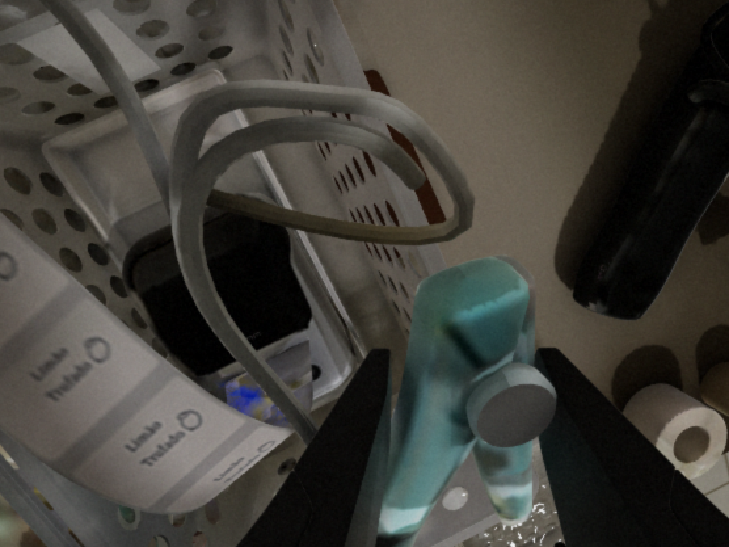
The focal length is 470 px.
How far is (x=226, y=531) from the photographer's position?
27.9cm

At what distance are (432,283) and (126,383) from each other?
121 mm

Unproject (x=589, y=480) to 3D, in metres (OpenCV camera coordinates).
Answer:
(0.037, 0.033, 0.070)

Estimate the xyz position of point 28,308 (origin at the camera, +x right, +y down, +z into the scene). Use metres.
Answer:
(-0.100, 0.012, 0.156)

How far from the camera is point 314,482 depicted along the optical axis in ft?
0.222

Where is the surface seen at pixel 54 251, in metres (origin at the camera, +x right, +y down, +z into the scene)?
(-0.153, -0.010, 0.259)

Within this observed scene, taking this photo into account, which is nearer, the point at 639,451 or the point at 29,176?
the point at 639,451

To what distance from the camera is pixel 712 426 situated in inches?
12.35

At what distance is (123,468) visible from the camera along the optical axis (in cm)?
16.6

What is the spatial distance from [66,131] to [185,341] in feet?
0.445

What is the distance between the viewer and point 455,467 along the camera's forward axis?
0.328 ft

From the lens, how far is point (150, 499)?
17.5cm

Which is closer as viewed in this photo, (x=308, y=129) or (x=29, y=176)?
(x=308, y=129)

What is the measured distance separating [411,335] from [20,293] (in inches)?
5.13

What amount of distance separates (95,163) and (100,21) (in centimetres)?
10.2

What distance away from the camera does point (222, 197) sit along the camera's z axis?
0.081 m

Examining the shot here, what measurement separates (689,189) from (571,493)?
278 mm

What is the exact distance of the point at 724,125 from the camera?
10.56 inches

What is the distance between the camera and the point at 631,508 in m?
0.059

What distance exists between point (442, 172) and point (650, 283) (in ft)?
0.969

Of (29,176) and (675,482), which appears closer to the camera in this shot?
(675,482)
